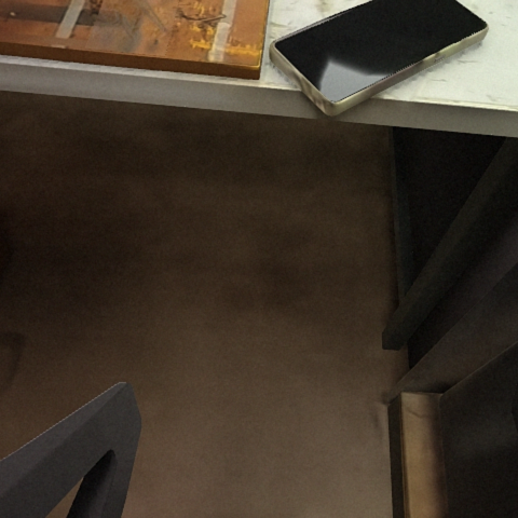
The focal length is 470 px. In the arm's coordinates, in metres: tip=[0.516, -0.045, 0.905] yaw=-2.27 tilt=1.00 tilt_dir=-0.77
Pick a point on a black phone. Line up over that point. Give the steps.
Black phone: at (350, 41)
Where the gripper would land: (268, 505)
Error right in the image ≈ 0.040 m
Error up in the image ≈ 0.280 m
Image right, in the arm's axes = (cos(yaw), sin(yaw)) = (cos(-2.27), sin(-2.27)) = (-0.644, -0.765)
Image up, in the arm's axes = (-sin(yaw), cos(yaw)) = (0.765, -0.644)
Move = error right × image right + error up × image up = 0.040 × (-0.644, -0.765) + 0.280 × (0.765, -0.644) = (0.188, -0.211) m
New position = tip + move = (0.516, -0.045) + (0.188, -0.211) = (0.704, -0.256) m
Length of the move = √(0.188² + (-0.211)²) = 0.283 m
Lined up to begin with (within 0.02 m)? 0.283 ≥ 0.02, so no
